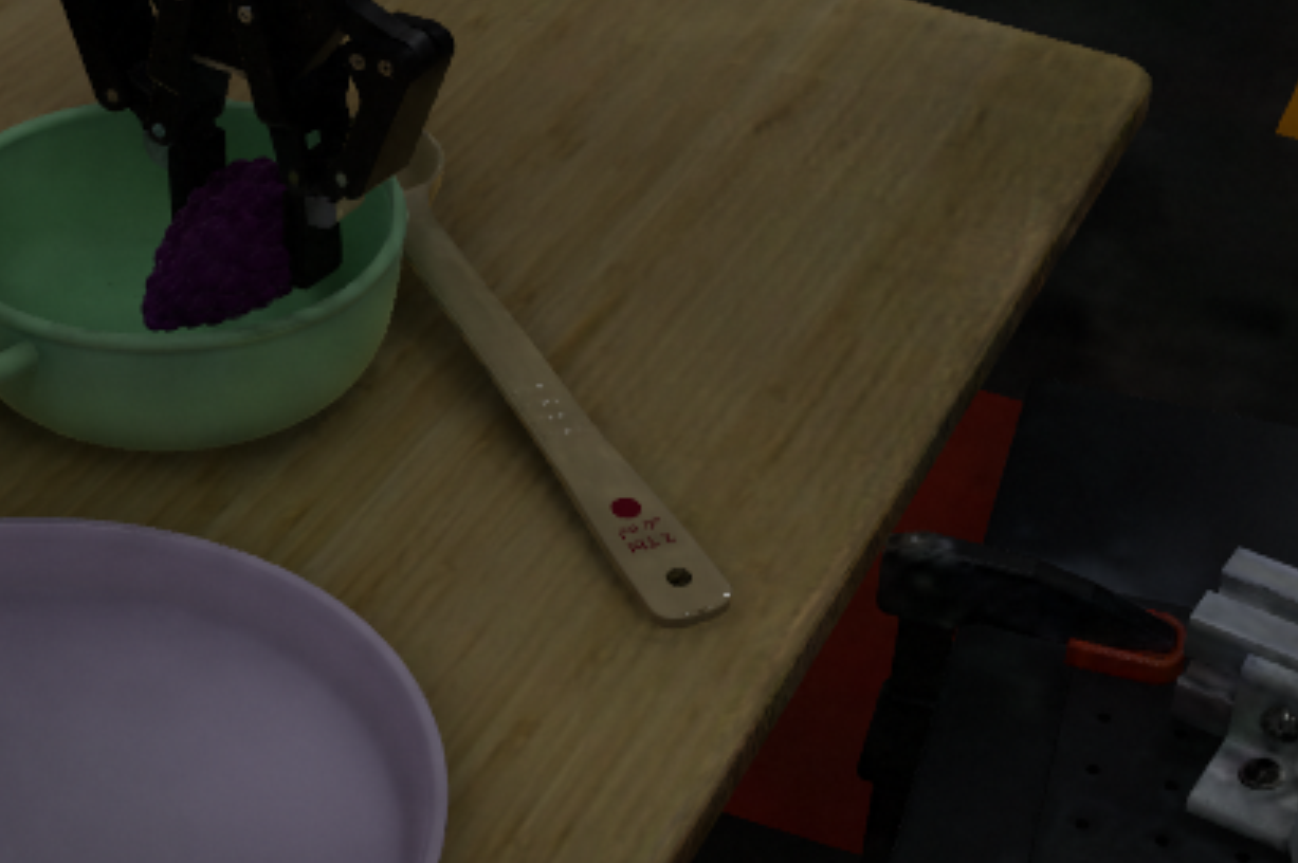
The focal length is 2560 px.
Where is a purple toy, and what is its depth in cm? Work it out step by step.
Location: (233, 268)
Opposite edges: (207, 178), (218, 323)
Apparent size = √((218 − 207)² + (323 − 178)²) = 145 px
Actual size ≈ 5.0 cm
Depth = focal length × actual size / apparent size = 2560 × 5.0 / 145 = 88.3 cm
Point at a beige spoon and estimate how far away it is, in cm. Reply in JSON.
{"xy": [636, 528], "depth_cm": 82.9}
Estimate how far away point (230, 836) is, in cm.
70.7
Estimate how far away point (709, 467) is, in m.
0.874
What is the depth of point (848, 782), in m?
1.926
